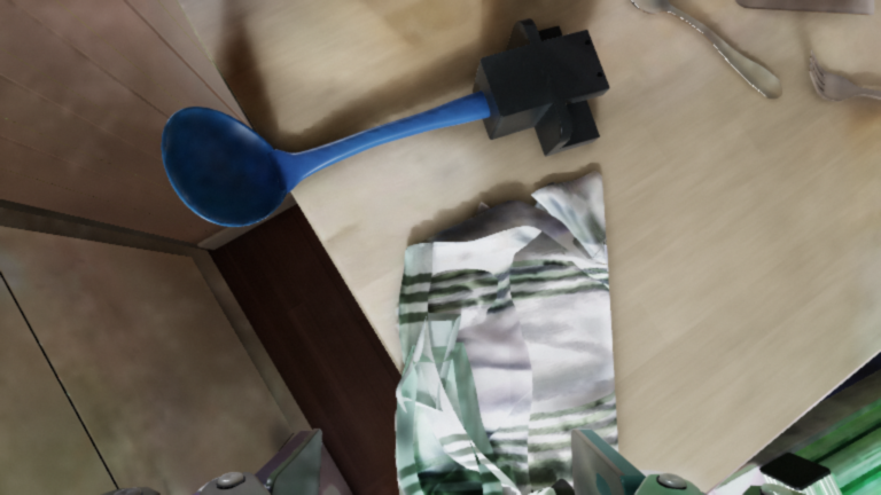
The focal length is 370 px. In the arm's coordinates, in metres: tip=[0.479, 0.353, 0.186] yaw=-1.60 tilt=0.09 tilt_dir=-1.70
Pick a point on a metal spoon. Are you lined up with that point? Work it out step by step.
Metal spoon: pixel (757, 77)
Spot straight below the gripper: (427, 370)
Offset right in the image ≈ 0.295 m
Offset up in the image ≈ 0.251 m
Image right, in the arm's axes = (cos(yaw), sin(yaw)) = (cos(-1.60), sin(-1.60)) = (-0.029, -1.000)
Image up, in the arm's axes = (-sin(yaw), cos(yaw)) = (1.000, -0.029)
Move = offset right · image right + offset up · image up = 0.295 · (-0.029, -1.000) + 0.251 · (1.000, -0.029) = (0.242, -0.302) m
Target = tip + move = (0.479, 0.353) + (0.242, -0.302) = (0.721, 0.051) m
Length of the move = √(0.242² + (-0.302)²) = 0.387 m
Lined up (within 0.02 m)? 0.387 ≥ 0.02, so no
